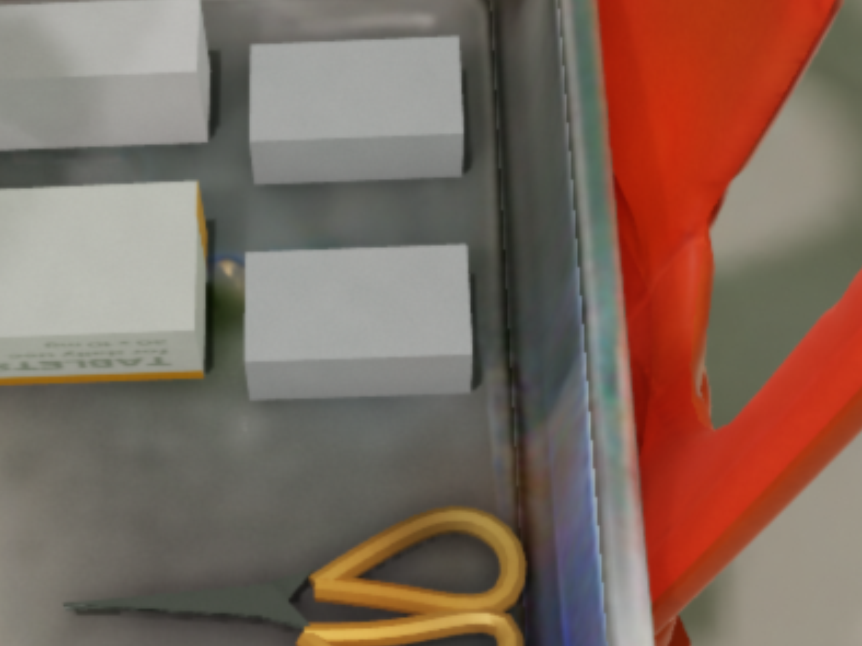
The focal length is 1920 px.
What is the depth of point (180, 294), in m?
0.676
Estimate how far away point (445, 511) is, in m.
0.654
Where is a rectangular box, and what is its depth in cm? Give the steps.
Position in the image: (110, 97)
Edge pixels: (77, 2), (84, 146)
Span in the image = √((84 - 77)² + (146 - 2)²) = 144 px
Physical span ≈ 5.4 cm
Distance from the camera = focal length × physical span / span in the image = 1920 × 5.4 / 144 = 72.0 cm
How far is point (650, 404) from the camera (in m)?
0.677
